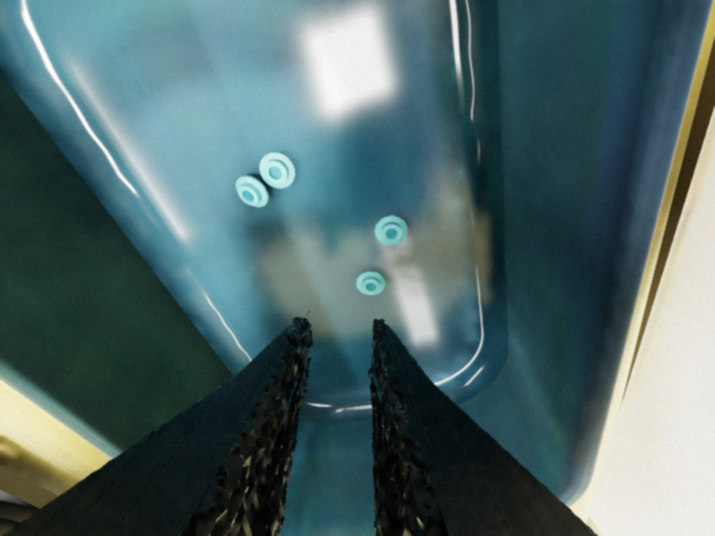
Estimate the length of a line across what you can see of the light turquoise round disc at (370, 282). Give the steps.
Real size ≈ 1.1 cm
Opposite edges: (356, 282), (385, 282)
Size in pixels = 385 - 356 = 29 px
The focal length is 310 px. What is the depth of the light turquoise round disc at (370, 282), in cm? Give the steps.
Depth = focal length · real size / size in pixels = 310 · 1.1 / 29 = 11.8 cm
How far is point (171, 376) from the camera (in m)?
0.11
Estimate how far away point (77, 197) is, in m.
0.09
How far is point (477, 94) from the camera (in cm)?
8.6
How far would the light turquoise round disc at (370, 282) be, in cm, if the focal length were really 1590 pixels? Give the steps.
Depth = focal length · real size / size in pixels = 1590 · 1.1 / 29 = 60.3 cm
